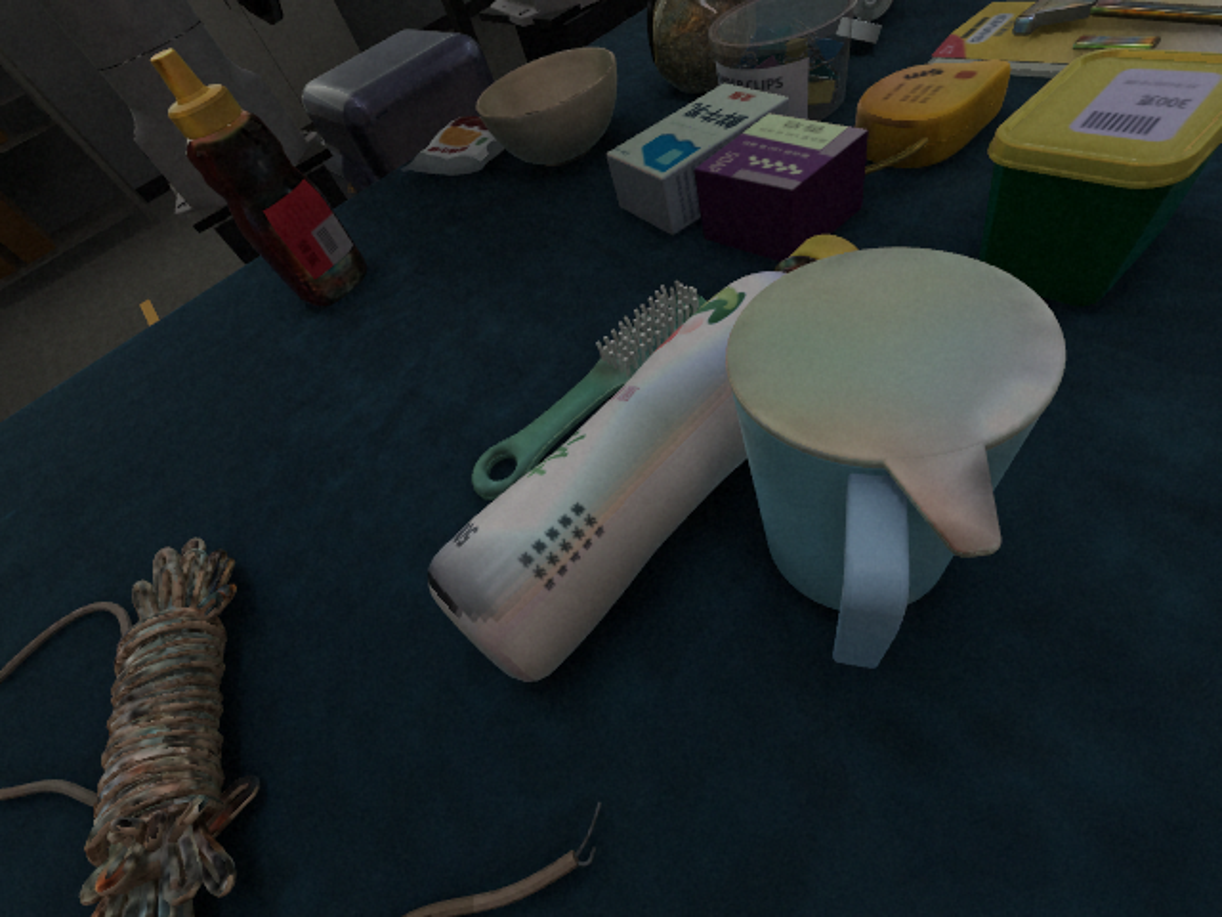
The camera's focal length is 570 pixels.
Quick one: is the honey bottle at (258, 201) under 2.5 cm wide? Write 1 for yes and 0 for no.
0
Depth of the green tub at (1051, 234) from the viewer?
Estimated at 24 cm.
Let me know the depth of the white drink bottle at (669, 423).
Roughly 21 cm.
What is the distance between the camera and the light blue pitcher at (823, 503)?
15 cm, roughly.
